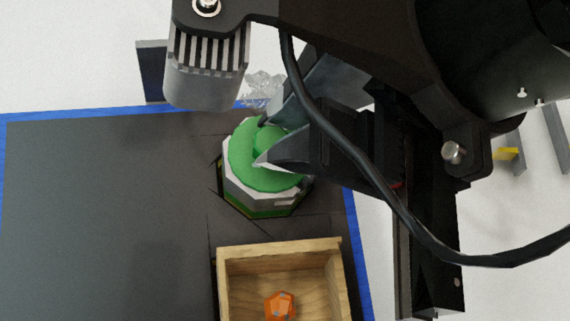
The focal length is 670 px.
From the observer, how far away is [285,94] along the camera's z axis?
0.275 m

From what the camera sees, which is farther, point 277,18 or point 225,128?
point 225,128

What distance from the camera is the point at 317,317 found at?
303 mm

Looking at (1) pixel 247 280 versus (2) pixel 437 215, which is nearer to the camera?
(2) pixel 437 215

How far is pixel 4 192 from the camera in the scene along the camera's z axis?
307mm

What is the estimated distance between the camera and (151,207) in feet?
1.020

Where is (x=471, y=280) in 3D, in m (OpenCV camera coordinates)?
(0.100, 0.065, 0.360)

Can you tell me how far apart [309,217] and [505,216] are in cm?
12.9

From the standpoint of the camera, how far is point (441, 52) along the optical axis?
0.194 meters

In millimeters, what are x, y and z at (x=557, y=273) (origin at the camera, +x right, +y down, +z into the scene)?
(149, 62, 366)

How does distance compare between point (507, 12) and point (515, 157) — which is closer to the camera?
point (507, 12)

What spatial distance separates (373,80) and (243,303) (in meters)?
0.141

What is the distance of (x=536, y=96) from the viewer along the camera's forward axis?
0.636ft

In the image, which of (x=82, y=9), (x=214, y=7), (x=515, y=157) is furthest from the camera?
(x=82, y=9)

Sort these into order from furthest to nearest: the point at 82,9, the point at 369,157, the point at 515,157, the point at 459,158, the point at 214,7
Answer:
1. the point at 82,9
2. the point at 515,157
3. the point at 369,157
4. the point at 459,158
5. the point at 214,7

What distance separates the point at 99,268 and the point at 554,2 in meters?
0.216

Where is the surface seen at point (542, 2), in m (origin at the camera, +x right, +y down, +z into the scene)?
(0.067, -0.041, 0.174)

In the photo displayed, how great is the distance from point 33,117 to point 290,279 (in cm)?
14.7

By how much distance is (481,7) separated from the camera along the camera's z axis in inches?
7.17

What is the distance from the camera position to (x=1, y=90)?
380mm

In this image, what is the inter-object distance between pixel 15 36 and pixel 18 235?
150mm

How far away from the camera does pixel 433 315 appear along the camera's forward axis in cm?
19.6

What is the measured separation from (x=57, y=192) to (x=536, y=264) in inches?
9.99
